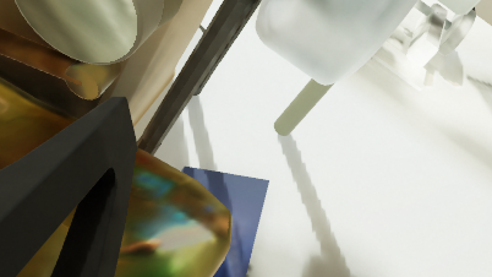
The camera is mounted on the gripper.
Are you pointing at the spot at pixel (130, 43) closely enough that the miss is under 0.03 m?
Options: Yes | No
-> No
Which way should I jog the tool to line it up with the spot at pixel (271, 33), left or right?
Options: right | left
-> left
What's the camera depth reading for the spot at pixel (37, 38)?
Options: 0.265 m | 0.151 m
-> 0.265 m
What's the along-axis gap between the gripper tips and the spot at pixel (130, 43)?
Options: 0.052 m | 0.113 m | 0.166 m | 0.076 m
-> 0.076 m
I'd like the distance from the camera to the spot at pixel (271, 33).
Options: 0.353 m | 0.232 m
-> 0.232 m
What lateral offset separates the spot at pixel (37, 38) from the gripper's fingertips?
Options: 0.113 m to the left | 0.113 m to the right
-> 0.113 m to the left
